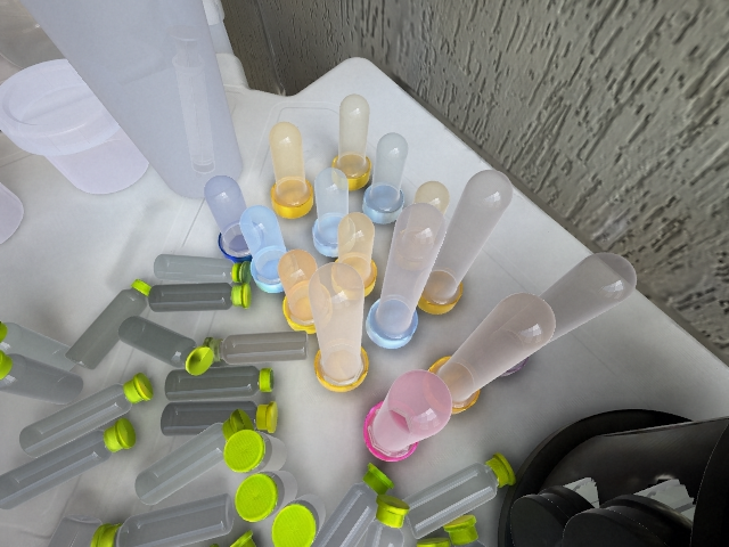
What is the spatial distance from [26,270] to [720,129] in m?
0.463

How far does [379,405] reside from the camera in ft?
0.711

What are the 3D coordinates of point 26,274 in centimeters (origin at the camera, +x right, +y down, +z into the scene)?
(-24.5, 0.0, 26.6)

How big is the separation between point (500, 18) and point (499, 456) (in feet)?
1.029

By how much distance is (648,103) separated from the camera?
0.236 m

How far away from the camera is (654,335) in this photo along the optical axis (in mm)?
260

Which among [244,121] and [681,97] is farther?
[244,121]

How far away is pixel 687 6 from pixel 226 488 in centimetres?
36.5

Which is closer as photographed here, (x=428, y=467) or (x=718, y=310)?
(x=428, y=467)

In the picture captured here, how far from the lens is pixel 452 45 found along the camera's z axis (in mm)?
337

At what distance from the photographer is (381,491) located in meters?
0.196

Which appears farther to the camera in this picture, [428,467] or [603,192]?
[603,192]

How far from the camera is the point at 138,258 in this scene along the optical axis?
0.903ft

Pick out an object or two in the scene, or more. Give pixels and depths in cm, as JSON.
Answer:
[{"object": "short tube", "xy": [288, 137], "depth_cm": 23.1}, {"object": "vial", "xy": [99, 414], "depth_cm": 20.8}, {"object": "tall tube", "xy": [332, 318], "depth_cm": 13.5}]

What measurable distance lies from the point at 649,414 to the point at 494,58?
286 millimetres

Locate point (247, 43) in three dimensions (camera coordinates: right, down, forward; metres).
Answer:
(-0.229, -0.450, 0.721)

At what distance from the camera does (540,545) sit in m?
0.155

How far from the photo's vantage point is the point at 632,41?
226 millimetres
